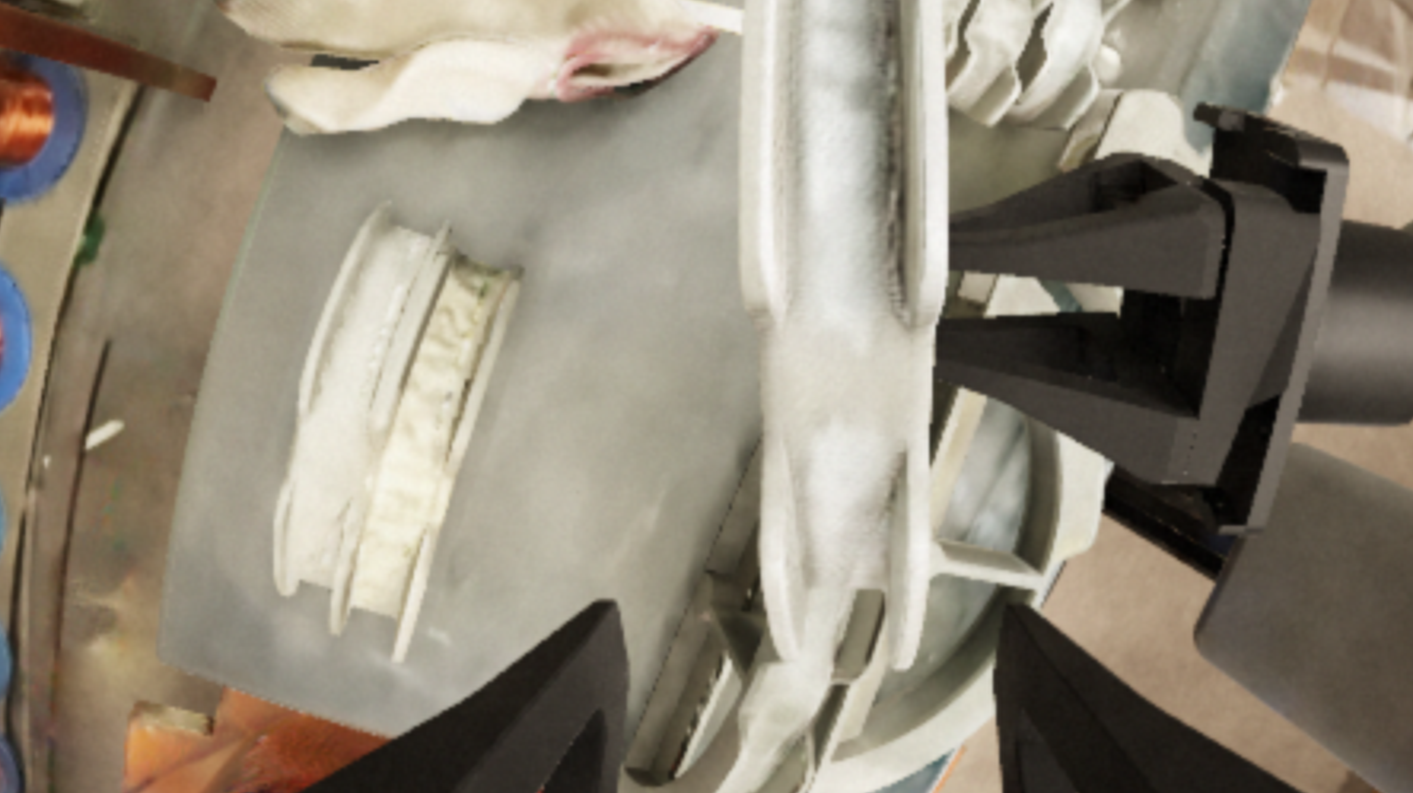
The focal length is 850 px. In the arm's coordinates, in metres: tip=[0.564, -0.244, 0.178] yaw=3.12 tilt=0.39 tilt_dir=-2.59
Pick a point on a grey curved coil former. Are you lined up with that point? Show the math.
Grey curved coil former: pixel (854, 81)
Where the gripper would land: (608, 328)
Gap right in the image ≈ 0.026 m
Gap up in the image ≈ 0.080 m
Image right, in the arm's axes = (cos(yaw), sin(yaw)) = (cos(3.12), sin(3.12)) = (-1.000, 0.022)
Image up, in the arm's axes = (-sin(yaw), cos(yaw)) = (-0.022, -1.000)
Move = gap right × image right + gap up × image up = 0.026 × (-1.000, 0.022) + 0.080 × (-0.022, -1.000) = (-0.028, -0.079) m
Goal = tip + move = (0.564, -0.244) + (-0.028, -0.079) = (0.536, -0.323) m
Distance to move = √((-0.028)² + (-0.079)²) = 0.084 m
Lined up (within 0.02 m)? 0.084 ≥ 0.02, so no
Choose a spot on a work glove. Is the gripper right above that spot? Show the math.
Work glove: pixel (424, 20)
Where the gripper would land: (608, 328)
Gap right in the image ≈ -0.072 m
Gap up in the image ≈ 0.132 m
Image right, in the arm's axes = (cos(yaw), sin(yaw)) = (cos(3.12), sin(3.12)) = (-1.000, 0.022)
Image up, in the arm's axes = (-sin(yaw), cos(yaw)) = (-0.022, -1.000)
Move = gap right × image right + gap up × image up = -0.072 × (-1.000, 0.022) + 0.132 × (-0.022, -1.000) = (0.069, -0.134) m
Goal = tip + move = (0.564, -0.244) + (0.069, -0.134) = (0.633, -0.378) m
Distance to move = √(0.069² + (-0.134)²) = 0.151 m
Lined up (within 0.02 m)? 0.151 ≥ 0.02, so no
